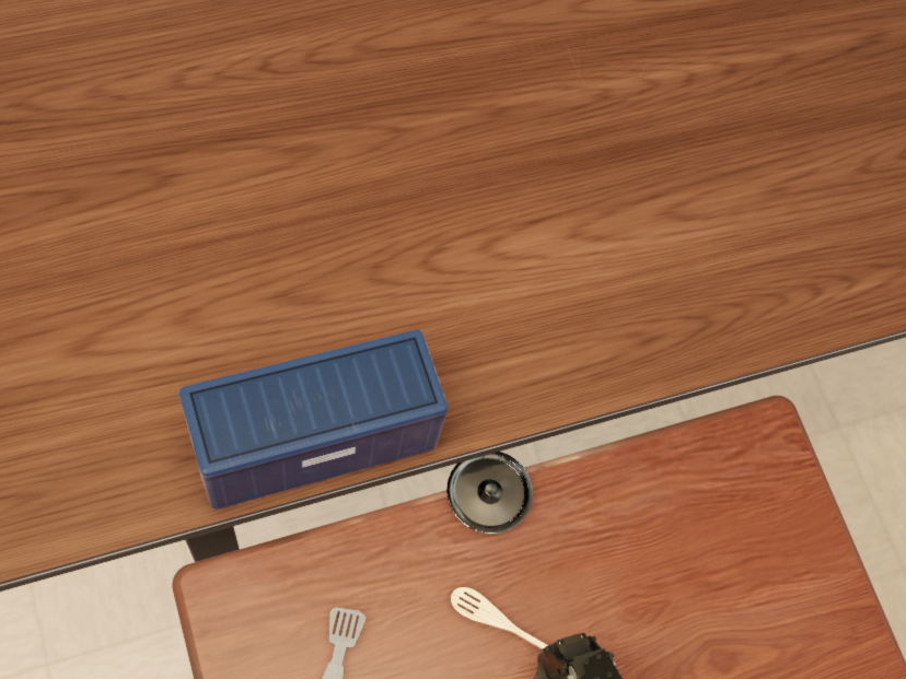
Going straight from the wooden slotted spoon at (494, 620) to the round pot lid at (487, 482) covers 15.6 cm.
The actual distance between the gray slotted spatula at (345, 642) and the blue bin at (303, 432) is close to 26.7 cm.
